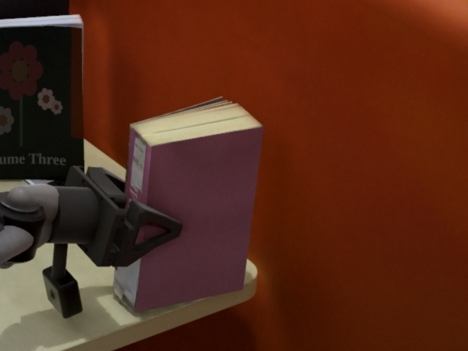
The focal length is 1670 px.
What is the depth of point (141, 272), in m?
1.714
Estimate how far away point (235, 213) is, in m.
1.731
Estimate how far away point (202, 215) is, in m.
1.713
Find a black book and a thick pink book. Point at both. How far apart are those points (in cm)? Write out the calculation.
Black book: pixel (9, 94), depth ≈ 192.2 cm
Thick pink book: pixel (180, 172), depth ≈ 167.5 cm
Offset in the image plane ≈ 20.7 cm
Depth offset = 192.2 - 167.5 = 24.7 cm
Total distance = sqrt(offset in the image plane^2 + depth offset^2) = sqrt(20.7^2 + 24.7^2) = 32.2 cm
